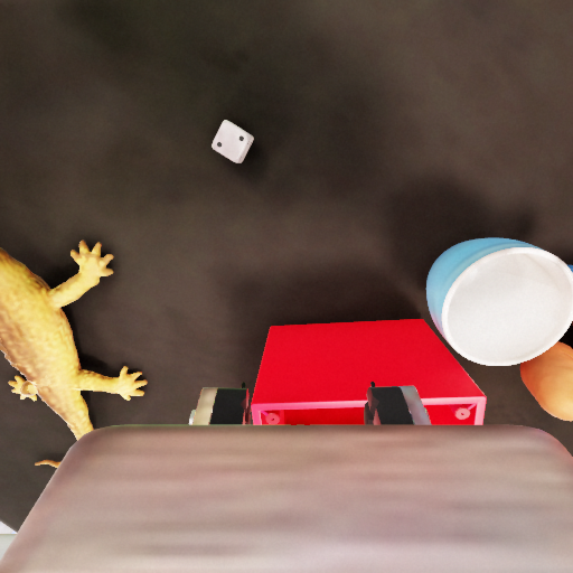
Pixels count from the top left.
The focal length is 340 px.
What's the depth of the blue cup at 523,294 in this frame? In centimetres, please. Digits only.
18.4

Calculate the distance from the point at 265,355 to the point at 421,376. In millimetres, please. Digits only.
81

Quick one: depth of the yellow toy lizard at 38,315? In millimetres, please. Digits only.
200

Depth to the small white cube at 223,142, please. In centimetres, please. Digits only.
17.5

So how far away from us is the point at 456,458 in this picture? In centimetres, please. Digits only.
5.2

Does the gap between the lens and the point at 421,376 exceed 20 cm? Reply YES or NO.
NO

